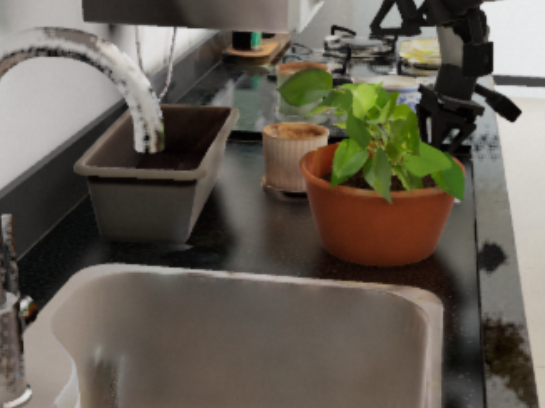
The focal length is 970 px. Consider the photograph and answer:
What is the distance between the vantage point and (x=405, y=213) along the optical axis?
116.4 centimetres

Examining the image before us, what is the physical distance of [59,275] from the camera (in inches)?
46.63

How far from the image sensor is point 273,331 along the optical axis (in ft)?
3.89

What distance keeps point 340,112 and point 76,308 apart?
0.41m

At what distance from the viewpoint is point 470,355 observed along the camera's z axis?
1.00m

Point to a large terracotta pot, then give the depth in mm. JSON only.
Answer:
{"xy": [387, 196], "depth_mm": 1137}

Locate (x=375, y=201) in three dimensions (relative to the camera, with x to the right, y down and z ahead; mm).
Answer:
(124, -3, 1155)

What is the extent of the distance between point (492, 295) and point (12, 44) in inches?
23.44

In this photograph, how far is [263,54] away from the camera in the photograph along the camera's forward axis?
7.280ft

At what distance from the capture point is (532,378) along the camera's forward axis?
91.8cm

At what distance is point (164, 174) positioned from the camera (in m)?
1.22

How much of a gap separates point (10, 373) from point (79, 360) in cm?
27.2

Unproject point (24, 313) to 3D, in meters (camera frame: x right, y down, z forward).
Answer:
(-0.230, 0.102, 0.920)

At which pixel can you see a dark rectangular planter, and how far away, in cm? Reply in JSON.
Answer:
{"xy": [181, 188], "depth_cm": 123.4}

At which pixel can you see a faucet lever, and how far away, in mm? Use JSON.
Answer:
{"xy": [29, 308], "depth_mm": 930}

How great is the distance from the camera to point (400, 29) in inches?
46.39
